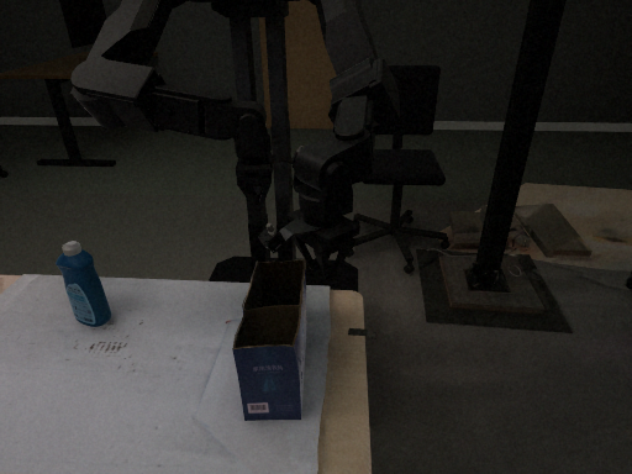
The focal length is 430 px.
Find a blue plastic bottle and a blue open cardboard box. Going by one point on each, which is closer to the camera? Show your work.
Blue plastic bottle: at (98, 310), depth ≈ 89.9 cm
Blue open cardboard box: at (257, 349), depth ≈ 64.2 cm
Comparison: 64.2 < 89.9
Closer to the camera: blue open cardboard box
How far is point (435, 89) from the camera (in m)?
2.246
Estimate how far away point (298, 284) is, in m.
0.881
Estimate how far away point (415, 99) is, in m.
2.278
